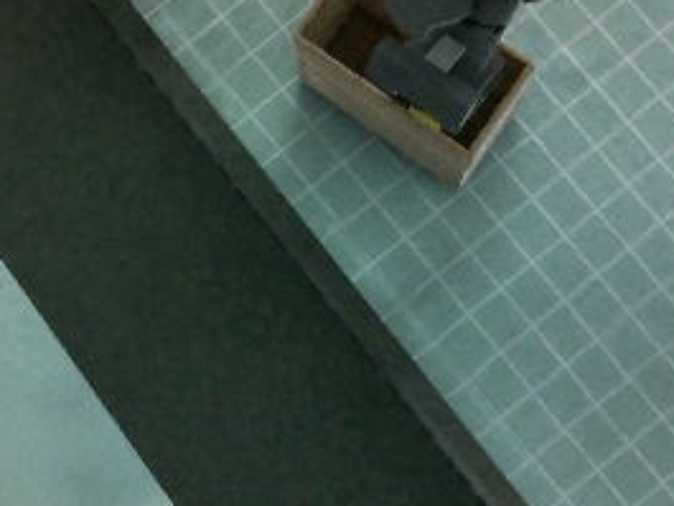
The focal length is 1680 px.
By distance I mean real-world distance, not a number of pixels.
**Question:** Can you estimate how far pixel x=334, y=464 is from pixel x=8, y=72?
**Answer:** approximately 0.73 metres

**Question:** depth of pixel x=334, y=464
**Answer:** approximately 2.30 metres

**Question:** Estimate the true distance between pixel x=161, y=82 and pixel x=80, y=235.
**Answer:** approximately 0.25 metres

